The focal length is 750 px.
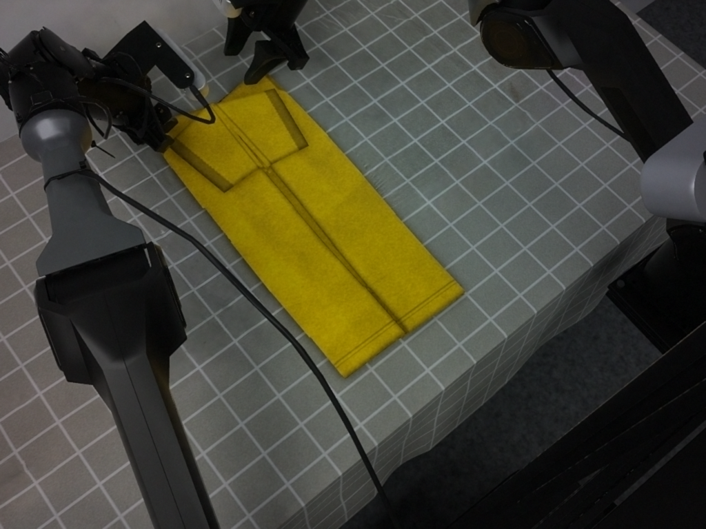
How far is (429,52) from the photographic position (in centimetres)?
100.9

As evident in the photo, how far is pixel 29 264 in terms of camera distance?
842 millimetres

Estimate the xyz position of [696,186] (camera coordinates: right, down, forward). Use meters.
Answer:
(0.117, -0.027, 0.255)

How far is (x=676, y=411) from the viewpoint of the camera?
1.237 feet

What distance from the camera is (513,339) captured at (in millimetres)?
865

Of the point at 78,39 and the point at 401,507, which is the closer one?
the point at 78,39

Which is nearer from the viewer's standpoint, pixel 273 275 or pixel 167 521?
pixel 167 521

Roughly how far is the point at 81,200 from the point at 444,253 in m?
0.433

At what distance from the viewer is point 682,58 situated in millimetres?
1024

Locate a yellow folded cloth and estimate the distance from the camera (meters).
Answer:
(330, 237), 0.864 meters

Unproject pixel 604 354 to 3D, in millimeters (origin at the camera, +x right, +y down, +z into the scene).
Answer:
(548, 196, 1630)

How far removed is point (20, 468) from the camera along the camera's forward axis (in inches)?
29.28

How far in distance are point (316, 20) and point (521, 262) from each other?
1.442 feet

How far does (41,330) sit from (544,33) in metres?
0.594

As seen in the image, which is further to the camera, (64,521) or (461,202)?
(461,202)

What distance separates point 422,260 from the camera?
85.7 centimetres

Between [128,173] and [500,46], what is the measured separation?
466 mm

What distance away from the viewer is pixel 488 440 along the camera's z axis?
1535 millimetres
